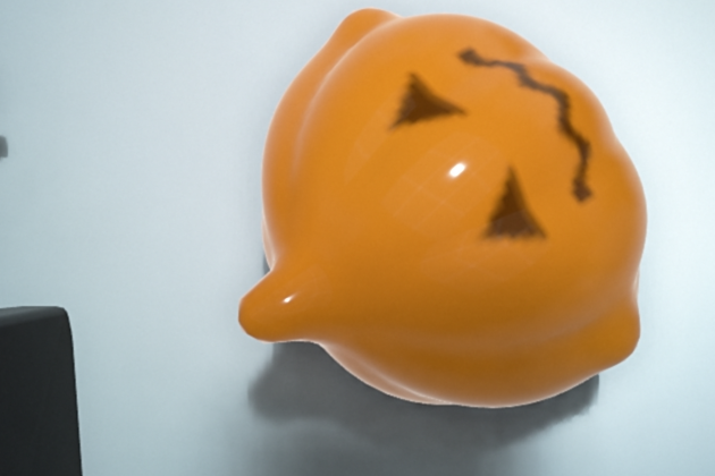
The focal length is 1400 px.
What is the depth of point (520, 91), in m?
0.118
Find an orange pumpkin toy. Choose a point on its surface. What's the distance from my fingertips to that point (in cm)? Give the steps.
Where the fingertips would meet: at (597, 423), depth ≈ 7.6 cm
Orange pumpkin toy: at (478, 240), depth ≈ 11.4 cm
Forward = object depth − fingertip depth = 11.4 − 7.6 = 3.8 cm
Right of the fingertips ≈ -0.4 cm
Down from the fingertips ≈ -0.8 cm
Distance = √(forward² + right² + down²) = √(3.8² + (-0.4)² + (-0.8)²) = 3.9 cm
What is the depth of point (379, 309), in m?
0.116
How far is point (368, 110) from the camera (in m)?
0.117
